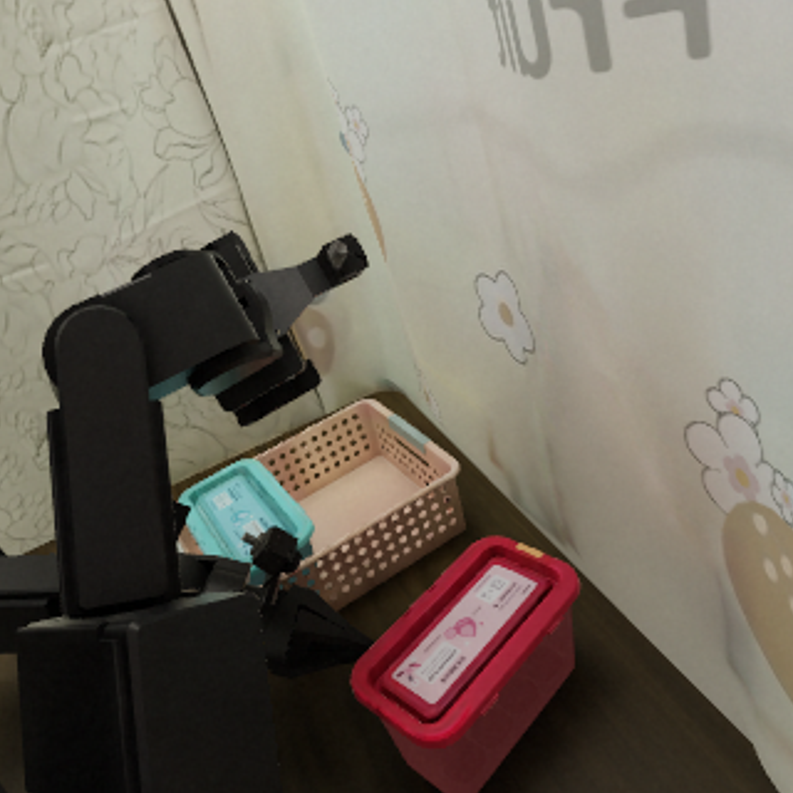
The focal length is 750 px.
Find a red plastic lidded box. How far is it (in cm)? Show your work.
Location: (439, 652)
Edges: (396, 746), (573, 570)
Size in pixels = sqrt((573 - 396)^2 + (746 - 570)^2) = 250 px
True size: about 18.8 cm
Distance from the camera = focal length * true size / size in pixels = 750 * 18.8 / 250 = 56.4 cm
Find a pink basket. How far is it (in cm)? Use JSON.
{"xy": [370, 489], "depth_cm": 90.7}
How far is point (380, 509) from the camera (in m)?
0.870
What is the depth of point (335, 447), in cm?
92.9
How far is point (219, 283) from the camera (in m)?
0.425
